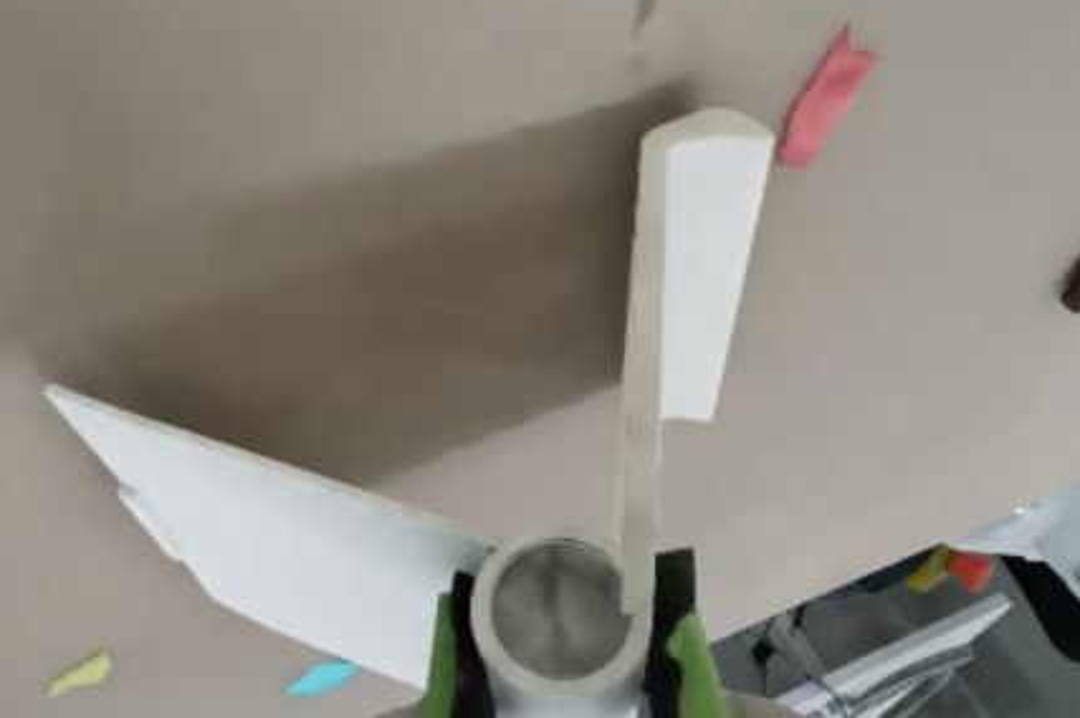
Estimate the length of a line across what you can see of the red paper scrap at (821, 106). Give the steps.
Physical size ≈ 3.0 cm
Endpoints: (786, 164), (853, 55)
Apparent size = sqrt((853 - 786)^2 + (164 - 55)^2) = 128 px
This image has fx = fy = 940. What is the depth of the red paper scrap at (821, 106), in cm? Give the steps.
Distance from the camera = focal length * physical size / apparent size = 940 * 3.0 / 128 = 22.0 cm
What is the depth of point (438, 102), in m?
0.172
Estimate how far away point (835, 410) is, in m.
0.367
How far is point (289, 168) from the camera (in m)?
0.168
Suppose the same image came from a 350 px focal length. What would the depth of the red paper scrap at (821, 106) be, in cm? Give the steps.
Distance from the camera = focal length * physical size / apparent size = 350 * 3.0 / 128 = 8.2 cm
